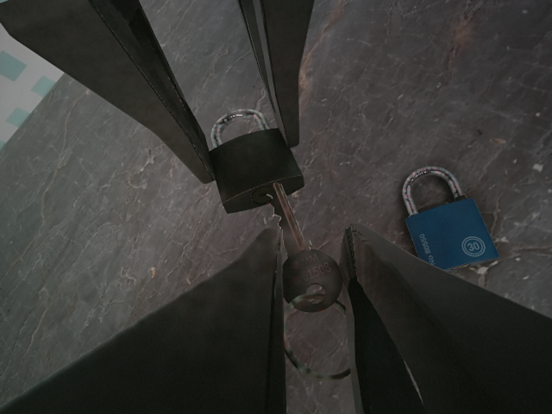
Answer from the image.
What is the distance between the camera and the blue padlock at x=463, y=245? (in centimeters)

18.2 centimeters.

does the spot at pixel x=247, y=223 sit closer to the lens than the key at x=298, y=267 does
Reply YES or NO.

NO.

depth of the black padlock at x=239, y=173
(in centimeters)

13.1 centimeters.

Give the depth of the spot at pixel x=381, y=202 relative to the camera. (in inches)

8.8 inches.

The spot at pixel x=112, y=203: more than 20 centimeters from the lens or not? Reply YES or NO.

YES.

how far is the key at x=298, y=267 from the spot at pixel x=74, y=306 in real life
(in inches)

12.4 inches.

